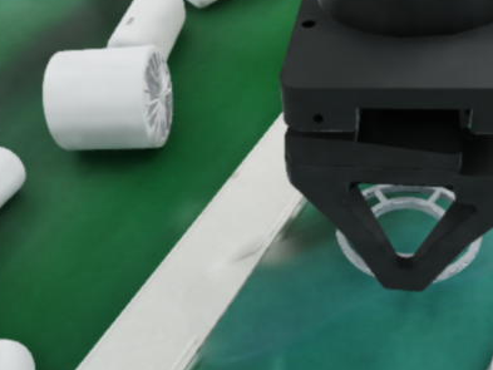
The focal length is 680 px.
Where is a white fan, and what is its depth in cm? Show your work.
Position in the image: (128, 80)
Opposite edges: (56, 53), (167, 68)
Size in pixels = √((167 − 56)² + (68 − 53)²) = 112 px
Physical size ≈ 6.0 cm
Depth = focal length × physical size / size in pixels = 680 × 6.0 / 112 = 36.4 cm
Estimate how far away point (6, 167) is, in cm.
34.5
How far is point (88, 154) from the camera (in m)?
0.38
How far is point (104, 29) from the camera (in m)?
0.49
